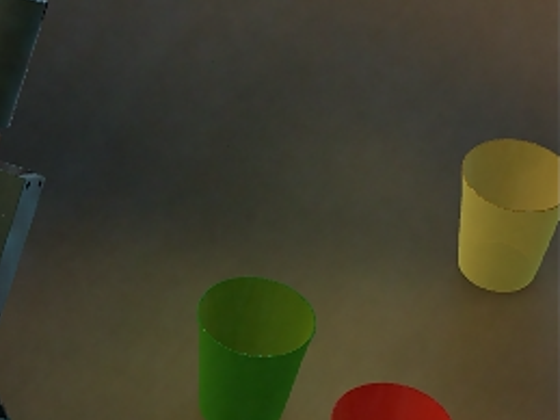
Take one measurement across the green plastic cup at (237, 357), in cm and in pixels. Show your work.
True size: about 6.8 cm
Endpoints: (199, 357), (304, 357)
Apparent size = 304 - 199 = 105 px
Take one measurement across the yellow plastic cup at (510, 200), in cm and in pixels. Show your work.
True size: about 10.5 cm
Endpoints: (505, 291), (514, 138)
Apparent size = sqrt((514 - 505)^2 + (291 - 138)^2) = 153 px
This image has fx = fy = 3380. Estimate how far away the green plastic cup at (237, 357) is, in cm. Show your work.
Distance = focal length * true size / apparent size = 3380 * 6.8 / 105 = 218.9 cm
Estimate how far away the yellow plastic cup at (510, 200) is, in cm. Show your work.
Distance = focal length * true size / apparent size = 3380 * 10.5 / 153 = 232.0 cm
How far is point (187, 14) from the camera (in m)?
2.537
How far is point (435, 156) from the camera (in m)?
2.437
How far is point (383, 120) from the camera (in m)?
2.463
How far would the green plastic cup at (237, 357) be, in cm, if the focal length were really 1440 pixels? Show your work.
Distance = focal length * true size / apparent size = 1440 * 6.8 / 105 = 93.3 cm
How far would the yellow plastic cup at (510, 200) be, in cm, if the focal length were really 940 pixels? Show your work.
Distance = focal length * true size / apparent size = 940 * 10.5 / 153 = 64.5 cm
